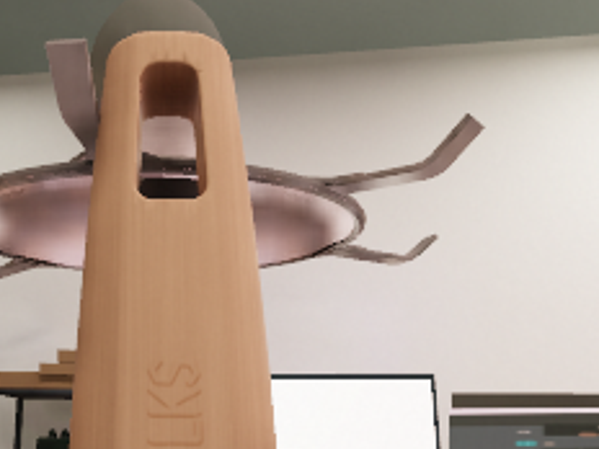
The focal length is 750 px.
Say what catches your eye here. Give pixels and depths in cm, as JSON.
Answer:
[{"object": "utensil stand", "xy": [27, 210], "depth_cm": 15.1}]

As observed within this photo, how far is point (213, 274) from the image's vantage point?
84mm

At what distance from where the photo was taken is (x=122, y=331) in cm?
7.9

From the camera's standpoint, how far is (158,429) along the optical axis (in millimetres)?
74

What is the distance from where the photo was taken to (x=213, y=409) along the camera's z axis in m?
0.076

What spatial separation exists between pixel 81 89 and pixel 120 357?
0.117 feet

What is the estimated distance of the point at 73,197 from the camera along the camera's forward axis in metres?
0.155

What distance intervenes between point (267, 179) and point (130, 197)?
3.4cm

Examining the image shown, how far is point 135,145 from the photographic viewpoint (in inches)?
3.59

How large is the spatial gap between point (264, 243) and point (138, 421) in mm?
103

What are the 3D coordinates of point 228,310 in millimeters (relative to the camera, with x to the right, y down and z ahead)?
(-8, 10, 83)

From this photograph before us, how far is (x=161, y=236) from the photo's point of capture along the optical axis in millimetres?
85

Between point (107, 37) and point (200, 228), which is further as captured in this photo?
point (107, 37)

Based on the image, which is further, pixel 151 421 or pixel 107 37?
pixel 107 37

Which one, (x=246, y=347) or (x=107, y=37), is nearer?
(x=246, y=347)

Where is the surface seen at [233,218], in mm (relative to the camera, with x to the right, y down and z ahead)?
(-8, -1, 90)

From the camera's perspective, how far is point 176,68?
0.100 m
